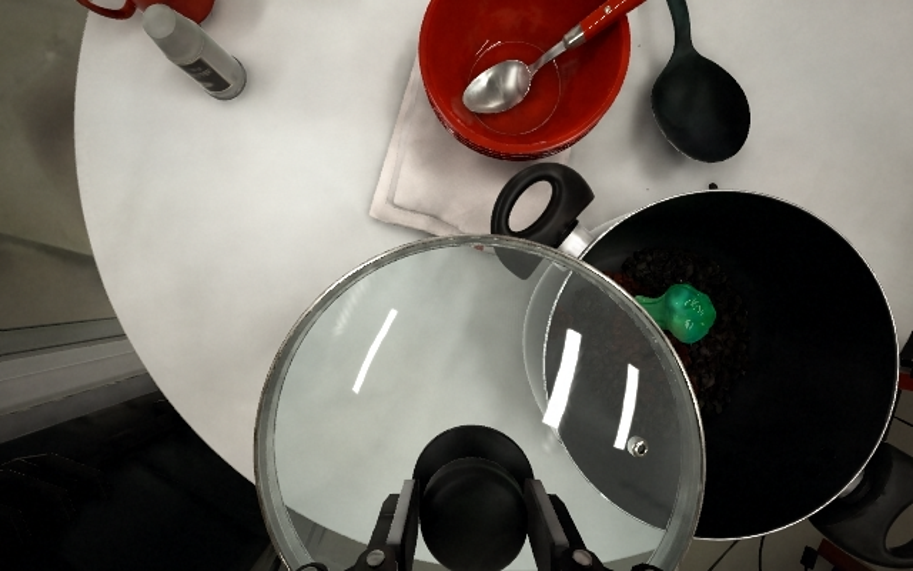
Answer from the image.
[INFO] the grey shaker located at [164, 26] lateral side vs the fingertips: left
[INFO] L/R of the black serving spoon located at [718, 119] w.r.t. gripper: right
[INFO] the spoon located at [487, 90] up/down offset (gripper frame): up: 10.9 in
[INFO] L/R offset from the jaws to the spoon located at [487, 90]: right: 0.9 in
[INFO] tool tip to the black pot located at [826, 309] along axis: 4.2 in
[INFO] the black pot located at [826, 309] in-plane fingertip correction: right: 11.3 in, up: 3.0 in
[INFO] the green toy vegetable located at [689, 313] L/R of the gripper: right
